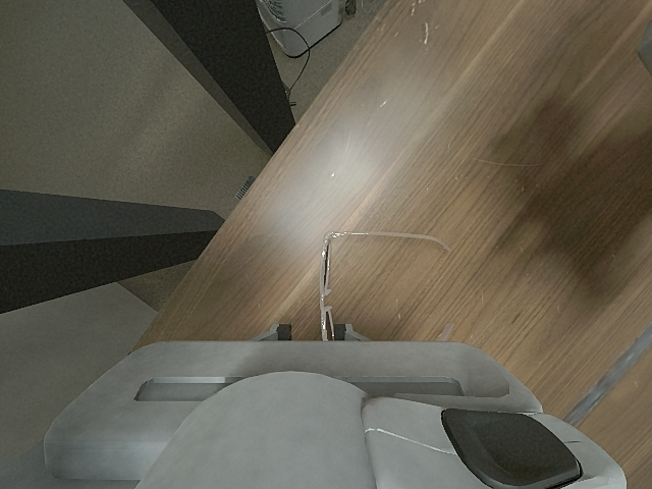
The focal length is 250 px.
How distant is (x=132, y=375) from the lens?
0.388 feet

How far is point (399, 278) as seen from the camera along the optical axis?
285 millimetres

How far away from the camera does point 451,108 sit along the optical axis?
26.8 centimetres

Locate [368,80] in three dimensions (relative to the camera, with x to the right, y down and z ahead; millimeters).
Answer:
(45, -175, 267)

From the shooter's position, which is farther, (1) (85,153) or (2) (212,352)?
(1) (85,153)

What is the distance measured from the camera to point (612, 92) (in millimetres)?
265

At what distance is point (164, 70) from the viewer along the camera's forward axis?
1.098m

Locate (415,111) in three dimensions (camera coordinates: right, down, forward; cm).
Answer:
(9.6, -14.4, 26.9)

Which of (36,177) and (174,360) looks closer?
(174,360)

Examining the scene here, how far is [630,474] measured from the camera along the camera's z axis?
303 millimetres

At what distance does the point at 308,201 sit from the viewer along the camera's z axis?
10.97 inches

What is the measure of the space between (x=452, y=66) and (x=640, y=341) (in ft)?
1.247

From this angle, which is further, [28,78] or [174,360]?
[28,78]

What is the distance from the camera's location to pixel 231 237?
283mm

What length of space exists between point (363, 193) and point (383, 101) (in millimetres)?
100

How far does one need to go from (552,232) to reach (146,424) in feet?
1.242

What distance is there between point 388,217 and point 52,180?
160.9 centimetres
